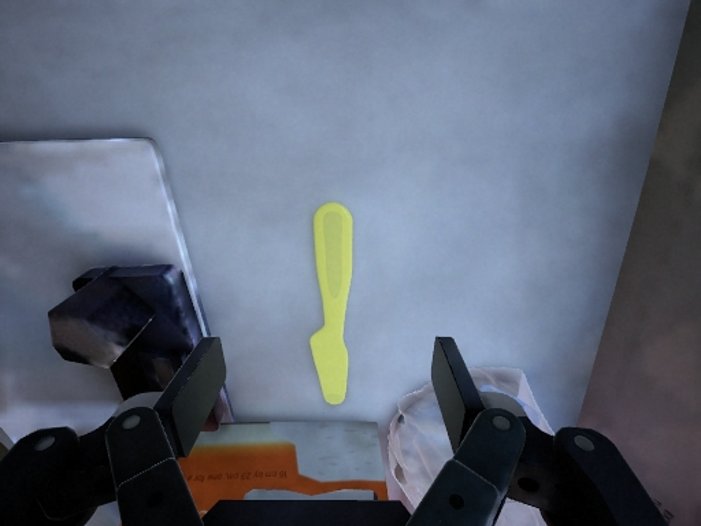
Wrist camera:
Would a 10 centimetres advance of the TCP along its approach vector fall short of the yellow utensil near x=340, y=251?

No.

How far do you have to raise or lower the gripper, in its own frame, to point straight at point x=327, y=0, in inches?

Up 5.4 inches.

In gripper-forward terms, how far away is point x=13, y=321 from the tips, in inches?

~2.7 inches.

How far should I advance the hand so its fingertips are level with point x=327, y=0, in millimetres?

~58 millimetres.

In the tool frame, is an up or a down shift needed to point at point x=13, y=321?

Down.

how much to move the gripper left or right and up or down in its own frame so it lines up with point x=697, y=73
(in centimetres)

Right 17.0 centimetres, up 10.9 centimetres.

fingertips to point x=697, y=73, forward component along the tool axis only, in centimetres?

~5.3 centimetres.

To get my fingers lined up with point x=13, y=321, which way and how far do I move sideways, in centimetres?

Left 22.1 centimetres.

